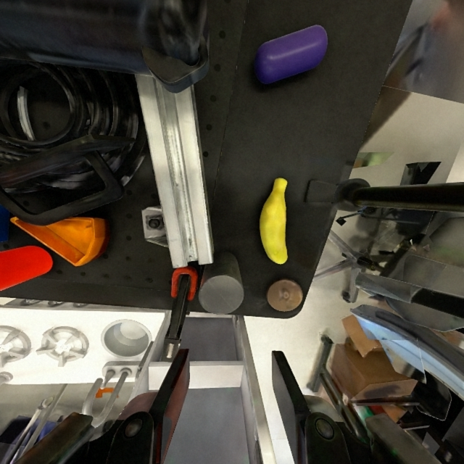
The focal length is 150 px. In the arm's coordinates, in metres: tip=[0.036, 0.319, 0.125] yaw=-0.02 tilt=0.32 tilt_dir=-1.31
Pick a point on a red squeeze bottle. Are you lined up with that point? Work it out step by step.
Red squeeze bottle: at (37, 262)
Spot straight below the gripper: (225, 306)
Gap right in the picture ~ -0.195 m
Gap up in the picture ~ 0.037 m
Picture right, in the arm's axes = (cos(yaw), sin(yaw)) = (cos(-0.02), sin(-0.02)) = (1.000, -0.020)
Picture up, in the arm's axes = (-sin(yaw), cos(yaw)) = (0.020, 1.000)
Move = gap right * picture right + gap up * picture up = -0.195 * (1.000, -0.020) + 0.037 * (0.020, 1.000) = (-0.194, 0.041) m
Goal = tip + move = (0.036, 0.319) + (-0.194, 0.041) = (-0.158, 0.360) m
Length of the move = sqrt((-0.194)**2 + 0.041**2) = 0.198 m
Lined up (within 0.02 m)? 0.198 >= 0.02, so no
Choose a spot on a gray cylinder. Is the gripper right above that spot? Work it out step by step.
Gray cylinder: at (221, 291)
Spot straight below the gripper: (225, 306)
Gap right in the picture ~ -0.003 m
Gap up in the picture ~ 0.016 m
Picture right, in the arm's axes = (cos(yaw), sin(yaw)) = (cos(-0.02), sin(-0.02)) = (1.000, -0.020)
Picture up, in the arm's axes = (-sin(yaw), cos(yaw)) = (0.020, 1.000)
Move = gap right * picture right + gap up * picture up = -0.003 * (1.000, -0.020) + 0.016 * (0.020, 1.000) = (-0.003, 0.016) m
Goal = tip + move = (0.036, 0.319) + (-0.003, 0.016) = (0.033, 0.335) m
Length of the move = sqrt((-0.003)**2 + 0.016**2) = 0.016 m
Lined up (within 0.02 m)? 0.016 < 0.02, so yes
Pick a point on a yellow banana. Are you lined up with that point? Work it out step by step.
Yellow banana: at (270, 234)
Spot straight below the gripper: (225, 306)
Gap right in the picture ~ 0.054 m
Gap up in the picture ~ 0.062 m
Picture right, in the arm's axes = (cos(yaw), sin(yaw)) = (cos(-0.02), sin(-0.02)) = (1.000, -0.020)
Picture up, in the arm's axes = (-sin(yaw), cos(yaw)) = (0.020, 1.000)
Move = gap right * picture right + gap up * picture up = 0.054 * (1.000, -0.020) + 0.062 * (0.020, 1.000) = (0.055, 0.061) m
Goal = tip + move = (0.036, 0.319) + (0.055, 0.061) = (0.091, 0.380) m
Length of the move = sqrt(0.055**2 + 0.061**2) = 0.082 m
Lined up (within 0.02 m)? 0.082 >= 0.02, so no
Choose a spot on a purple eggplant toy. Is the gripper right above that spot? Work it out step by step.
Purple eggplant toy: at (305, 45)
Spot straight below the gripper: (225, 306)
Gap right in the picture ~ 0.074 m
Gap up in the picture ~ 0.235 m
Picture right, in the arm's axes = (cos(yaw), sin(yaw)) = (cos(-0.02), sin(-0.02)) = (1.000, -0.020)
Picture up, in the arm's axes = (-sin(yaw), cos(yaw)) = (0.020, 1.000)
Move = gap right * picture right + gap up * picture up = 0.074 * (1.000, -0.020) + 0.235 * (0.020, 1.000) = (0.079, 0.234) m
Goal = tip + move = (0.036, 0.319) + (0.079, 0.234) = (0.115, 0.553) m
Length of the move = sqrt(0.079**2 + 0.234**2) = 0.247 m
Lined up (within 0.02 m)? 0.247 >= 0.02, so no
